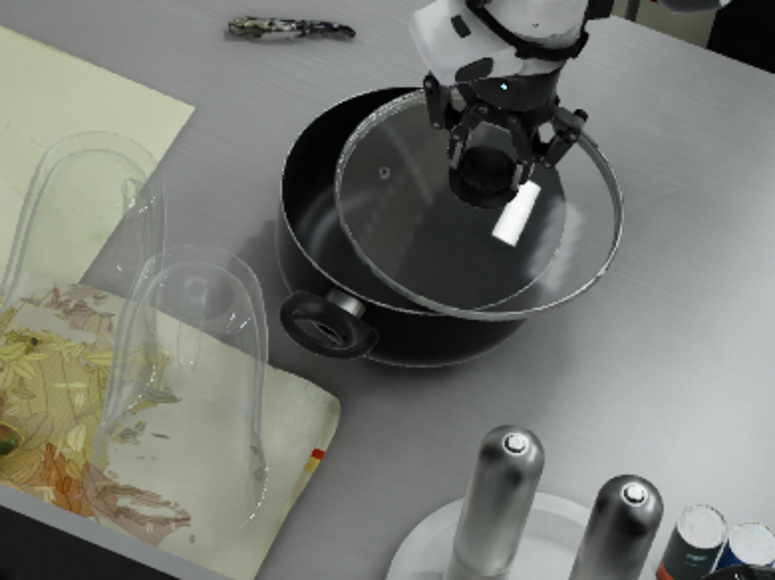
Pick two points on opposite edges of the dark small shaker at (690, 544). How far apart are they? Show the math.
Real size ≈ 3.9 cm
Opposite edges: (670, 536), (717, 555)
Apparent size = √((717 − 670)² + (555 − 536)²) = 51 px
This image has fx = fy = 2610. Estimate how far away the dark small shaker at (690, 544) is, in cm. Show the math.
Distance from the camera = focal length × real size ÷ apparent size = 2610 × 3.9 ÷ 51 = 199.6 cm
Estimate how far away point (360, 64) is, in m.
2.413
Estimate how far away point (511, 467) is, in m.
1.904
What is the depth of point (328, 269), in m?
2.259
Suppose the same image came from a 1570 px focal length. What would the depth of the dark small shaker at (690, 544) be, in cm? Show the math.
Distance from the camera = focal length × real size ÷ apparent size = 1570 × 3.9 ÷ 51 = 120.1 cm
